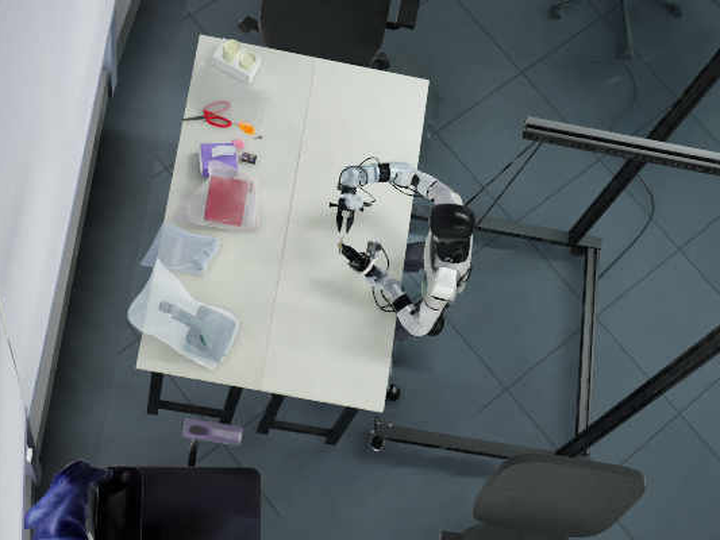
1. Tell me how far it is between the white box at (224, 66) and the translucent plastic bag at (215, 96). Answer in centimetres. Use a full sentence.
The actual distance between the white box at (224, 66) and the translucent plastic bag at (215, 96) is close to 11 centimeters.
2. Find the depth of the spot at (135, 110). Answer in centimetres. Use a full sentence.
The distance between the lens and the spot at (135, 110) is 544 centimeters.
3. Less than 800 centimeters between the lens and the spot at (584, 168)? (Y/N)
Y
4. How far does the white box at (224, 66) lie from the point of view of this shot in centimetres? Use a full sentence.
Relative to the camera, the white box at (224, 66) sits at a depth of 467 centimeters.
5. How far back from the lens is the translucent plastic bag at (215, 96) in centimetres? Use a full sentence.
The range from the camera to the translucent plastic bag at (215, 96) is 465 centimeters.
